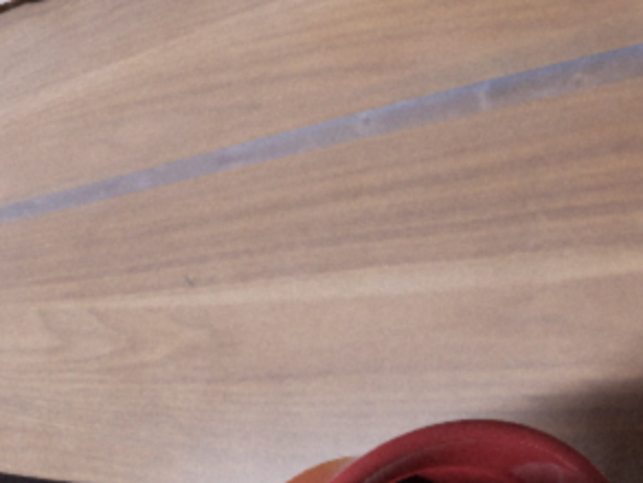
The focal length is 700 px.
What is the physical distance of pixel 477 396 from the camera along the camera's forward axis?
0.269 m

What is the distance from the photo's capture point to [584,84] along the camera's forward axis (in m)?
0.273

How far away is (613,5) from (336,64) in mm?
145

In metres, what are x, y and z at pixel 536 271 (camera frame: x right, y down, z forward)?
(0.085, 0.013, 0.268)

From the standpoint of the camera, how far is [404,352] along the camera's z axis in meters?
0.292

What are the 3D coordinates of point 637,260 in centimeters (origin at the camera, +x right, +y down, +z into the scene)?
(11.9, 0.9, 24.5)

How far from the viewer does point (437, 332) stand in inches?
11.26

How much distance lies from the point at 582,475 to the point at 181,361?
0.255m

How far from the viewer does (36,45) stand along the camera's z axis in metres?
0.558

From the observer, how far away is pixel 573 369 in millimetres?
250

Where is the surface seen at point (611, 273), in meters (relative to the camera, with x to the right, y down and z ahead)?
(0.110, 0.014, 0.250)

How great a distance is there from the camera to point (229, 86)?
39.6cm

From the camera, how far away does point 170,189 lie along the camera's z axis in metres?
0.403

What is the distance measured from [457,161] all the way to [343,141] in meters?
0.064

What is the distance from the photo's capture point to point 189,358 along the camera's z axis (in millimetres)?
361
